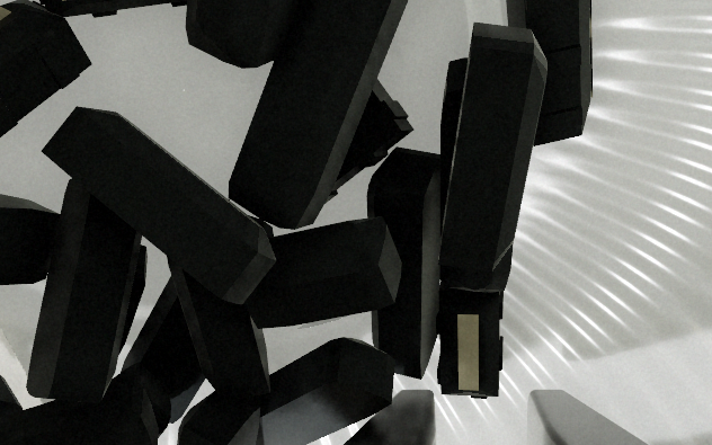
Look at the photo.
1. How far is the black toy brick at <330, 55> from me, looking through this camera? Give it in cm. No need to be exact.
8 centimeters
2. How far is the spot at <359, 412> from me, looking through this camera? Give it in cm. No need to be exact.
10 centimeters
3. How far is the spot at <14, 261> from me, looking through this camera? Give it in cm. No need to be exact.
9 centimeters
